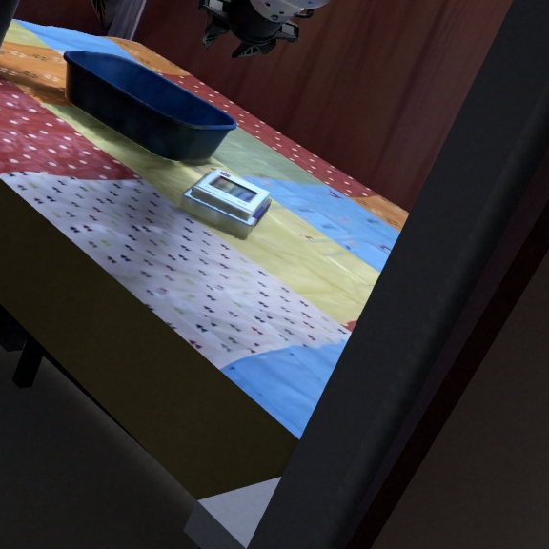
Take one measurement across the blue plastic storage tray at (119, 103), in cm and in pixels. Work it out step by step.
True size ≈ 23.6 cm
Edge pixels: (66, 62), (216, 148)
Apparent size = √((216 - 66)² + (148 - 62)²) = 173 px
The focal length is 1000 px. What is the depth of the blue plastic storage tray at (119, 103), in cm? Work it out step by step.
Depth = focal length · true size / apparent size = 1000 · 23.6 / 173 = 136.4 cm
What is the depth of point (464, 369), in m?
0.605
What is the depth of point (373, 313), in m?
0.595
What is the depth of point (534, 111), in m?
0.531
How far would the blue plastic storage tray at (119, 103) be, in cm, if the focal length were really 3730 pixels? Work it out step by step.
Depth = focal length · true size / apparent size = 3730 · 23.6 / 173 = 508.8 cm
